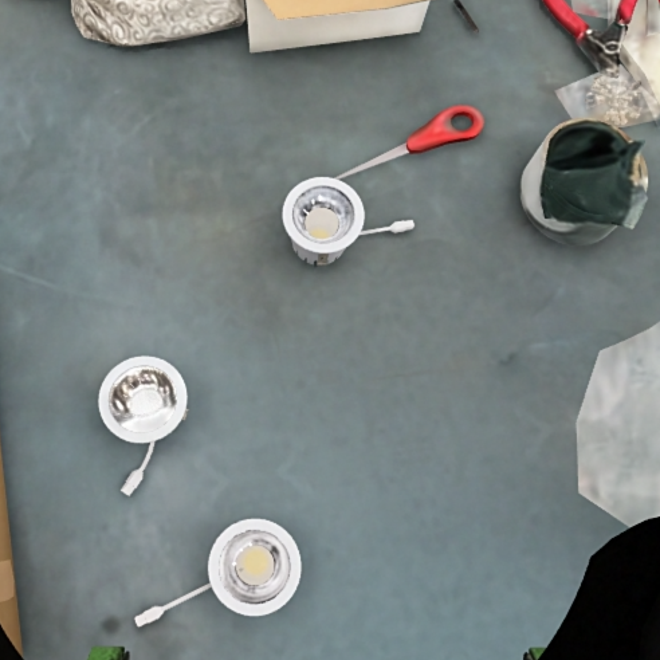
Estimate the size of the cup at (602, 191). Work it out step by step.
True span ≈ 9.8 cm
Edges: (531, 158), (642, 210)
Span in the image = √((642 − 531)² + (210 − 158)²) = 123 px
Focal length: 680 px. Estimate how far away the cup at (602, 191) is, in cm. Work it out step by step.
Distance from the camera = focal length × true span ÷ span in the image = 680 × 9.8 ÷ 123 = 54.2 cm
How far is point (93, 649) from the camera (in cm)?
14.8
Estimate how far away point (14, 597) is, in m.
0.518
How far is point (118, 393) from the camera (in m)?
0.519
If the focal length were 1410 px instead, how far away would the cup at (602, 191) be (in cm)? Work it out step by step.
Distance from the camera = focal length × true span ÷ span in the image = 1410 × 9.8 ÷ 123 = 112.3 cm
